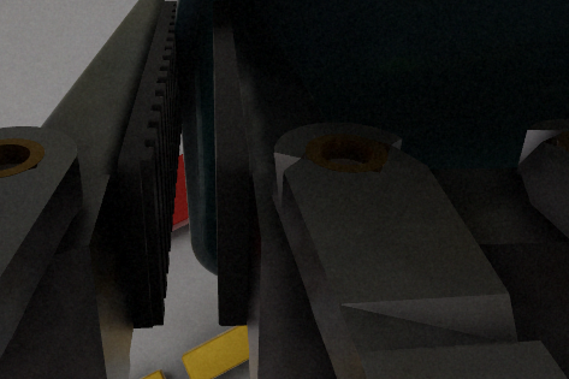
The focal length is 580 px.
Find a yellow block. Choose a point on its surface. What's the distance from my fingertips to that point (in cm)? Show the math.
Where the fingertips would meet: pixel (197, 55), depth ≈ 11.1 cm
Yellow block: pixel (196, 363), depth ≈ 22.5 cm
Forward = object depth - fingertip depth = 22.5 - 11.1 = 11.4 cm
Right of the fingertips ≈ -0.9 cm
Down from the fingertips ≈ 10.3 cm
Distance = sqrt(forward^2 + right^2 + down^2) = sqrt(11.4^2 + (-0.9)^2 + 10.3^2) = 15.4 cm
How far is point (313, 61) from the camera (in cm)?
18.3
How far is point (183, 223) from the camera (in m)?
0.26
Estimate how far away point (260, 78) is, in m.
0.07
